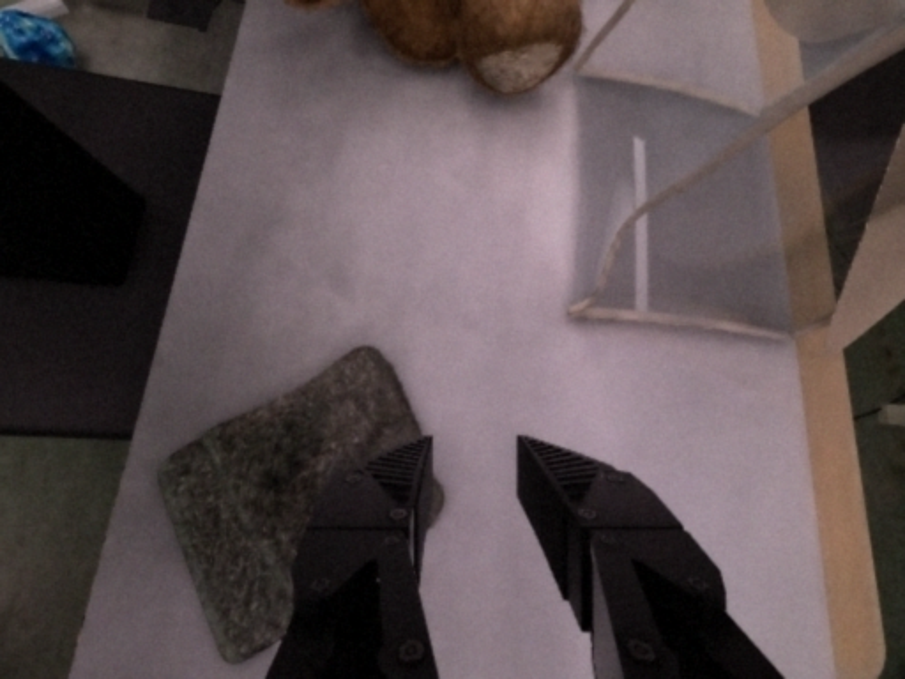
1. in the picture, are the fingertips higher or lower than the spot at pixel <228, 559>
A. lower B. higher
B. higher
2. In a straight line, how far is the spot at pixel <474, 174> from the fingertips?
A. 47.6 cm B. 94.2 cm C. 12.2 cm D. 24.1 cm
D. 24.1 cm
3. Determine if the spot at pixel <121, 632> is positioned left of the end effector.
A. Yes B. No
A. Yes
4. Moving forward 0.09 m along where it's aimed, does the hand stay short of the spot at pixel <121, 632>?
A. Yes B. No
B. No
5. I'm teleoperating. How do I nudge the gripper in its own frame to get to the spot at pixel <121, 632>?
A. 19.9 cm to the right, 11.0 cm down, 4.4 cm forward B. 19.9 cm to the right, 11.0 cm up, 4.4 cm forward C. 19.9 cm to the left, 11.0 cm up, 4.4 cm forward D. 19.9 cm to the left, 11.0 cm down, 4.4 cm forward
D. 19.9 cm to the left, 11.0 cm down, 4.4 cm forward
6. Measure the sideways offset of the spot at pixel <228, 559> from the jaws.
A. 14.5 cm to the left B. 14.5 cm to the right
A. 14.5 cm to the left
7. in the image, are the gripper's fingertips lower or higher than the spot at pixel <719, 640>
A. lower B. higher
B. higher
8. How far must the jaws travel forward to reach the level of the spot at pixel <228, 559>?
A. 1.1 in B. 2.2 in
B. 2.2 in
